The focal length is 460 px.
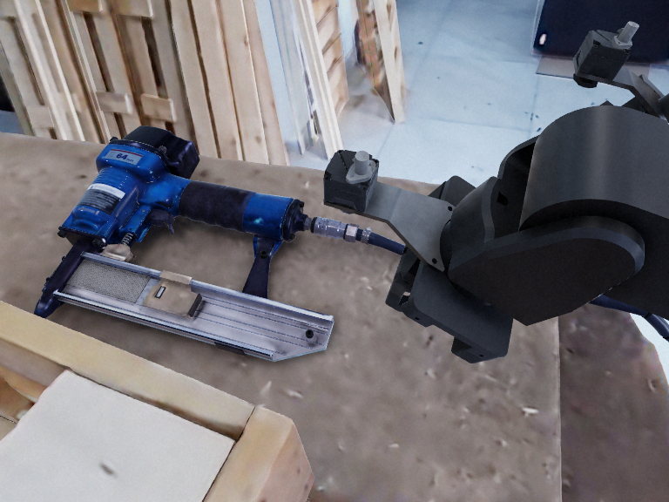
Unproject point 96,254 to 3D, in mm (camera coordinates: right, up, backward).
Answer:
(-271, -4, -526)

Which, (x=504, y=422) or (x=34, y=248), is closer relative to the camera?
(x=504, y=422)

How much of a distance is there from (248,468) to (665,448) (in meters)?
0.404

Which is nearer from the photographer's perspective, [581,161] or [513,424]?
[581,161]

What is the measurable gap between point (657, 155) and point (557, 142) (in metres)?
0.038

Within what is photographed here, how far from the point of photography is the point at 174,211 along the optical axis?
56.9 cm

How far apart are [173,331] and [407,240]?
315 millimetres

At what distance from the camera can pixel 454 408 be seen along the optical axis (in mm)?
418

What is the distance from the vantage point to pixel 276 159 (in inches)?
78.33

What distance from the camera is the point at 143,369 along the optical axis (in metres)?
0.214

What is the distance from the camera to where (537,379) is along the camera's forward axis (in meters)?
0.429

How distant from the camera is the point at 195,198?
0.558 m

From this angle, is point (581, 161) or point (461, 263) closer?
point (581, 161)

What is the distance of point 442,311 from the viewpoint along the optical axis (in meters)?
0.254

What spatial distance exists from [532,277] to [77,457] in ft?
0.688

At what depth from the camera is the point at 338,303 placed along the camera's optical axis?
1.654 ft

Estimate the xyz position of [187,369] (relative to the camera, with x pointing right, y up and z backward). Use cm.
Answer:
(-14.8, -12.0, -46.6)
